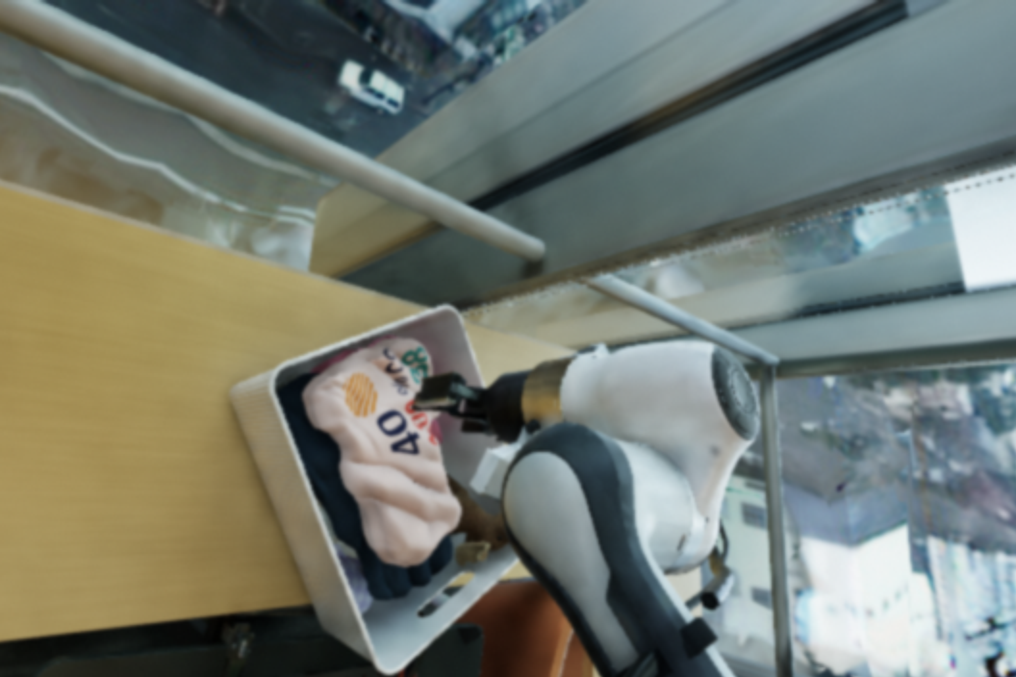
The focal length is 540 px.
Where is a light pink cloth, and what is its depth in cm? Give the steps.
Pixel: (399, 476)
Endpoints: (353, 354), (440, 538)
Apparent span = sqrt((440 - 353)^2 + (538 - 354)^2) = 204 px
Physical span ≈ 25.4 cm
Distance = focal length * physical span / apparent span = 540 * 25.4 / 204 = 67.2 cm
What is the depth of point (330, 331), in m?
0.793
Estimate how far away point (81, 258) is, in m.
0.601
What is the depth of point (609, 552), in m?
0.303
